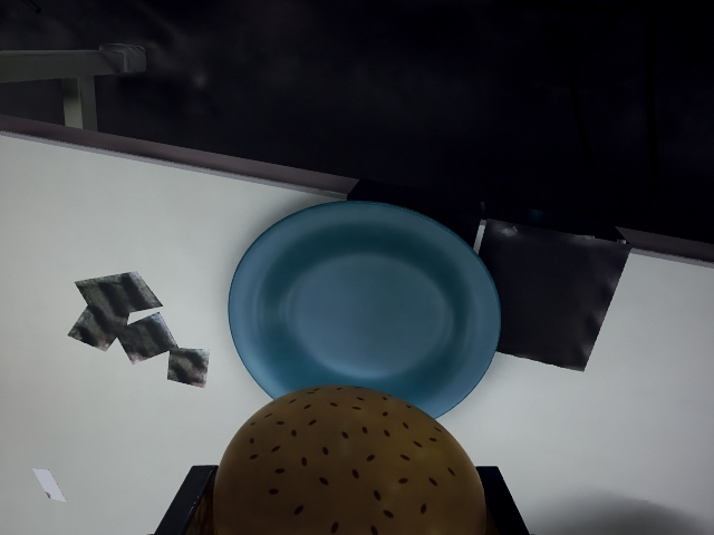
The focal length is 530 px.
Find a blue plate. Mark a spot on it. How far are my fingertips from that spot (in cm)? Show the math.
Where the fingertips would meet: at (344, 483), depth ≈ 15.3 cm
Blue plate: at (378, 297), depth ≈ 20.2 cm
Ahead = object depth − fingertip depth = 20.2 − 15.3 = 4.9 cm
Right of the fingertips ≈ 1.2 cm
Down from the fingertips ≈ -5.1 cm
Distance = √(ahead² + right² + down²) = √(4.9² + 1.2² + (-5.1)²) = 7.2 cm
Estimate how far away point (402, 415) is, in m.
0.137
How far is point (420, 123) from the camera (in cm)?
92.0
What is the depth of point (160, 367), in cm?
24.0
